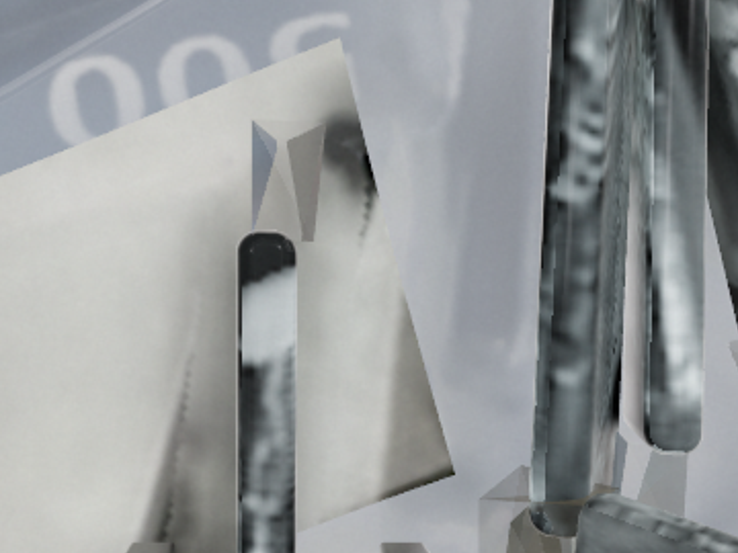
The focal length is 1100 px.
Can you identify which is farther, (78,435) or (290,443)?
(78,435)

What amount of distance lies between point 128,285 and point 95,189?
13 millimetres

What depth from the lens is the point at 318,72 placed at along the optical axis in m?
0.15

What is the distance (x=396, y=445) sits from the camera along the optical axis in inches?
5.85

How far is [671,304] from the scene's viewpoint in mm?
131

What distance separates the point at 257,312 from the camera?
117mm

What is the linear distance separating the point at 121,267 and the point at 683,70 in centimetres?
7.3

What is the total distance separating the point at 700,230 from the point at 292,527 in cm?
5.8

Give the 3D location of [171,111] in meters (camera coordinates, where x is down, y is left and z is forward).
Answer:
(-0.022, 0.026, 0.144)

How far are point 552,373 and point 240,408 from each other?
3.4cm

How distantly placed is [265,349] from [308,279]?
0.100 feet

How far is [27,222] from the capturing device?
14.0 centimetres

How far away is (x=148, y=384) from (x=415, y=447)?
37 mm

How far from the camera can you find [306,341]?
0.15 m

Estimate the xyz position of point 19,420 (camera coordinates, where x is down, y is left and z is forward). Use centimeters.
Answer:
(1.9, 4.5, 14.0)

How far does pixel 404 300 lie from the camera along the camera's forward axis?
0.15 meters

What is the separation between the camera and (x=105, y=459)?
142mm

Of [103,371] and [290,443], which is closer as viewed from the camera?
[290,443]

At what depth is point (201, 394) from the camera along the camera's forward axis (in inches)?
5.68

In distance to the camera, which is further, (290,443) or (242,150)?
(242,150)

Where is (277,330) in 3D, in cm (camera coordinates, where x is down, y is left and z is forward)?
(0.6, 1.0, 11.7)
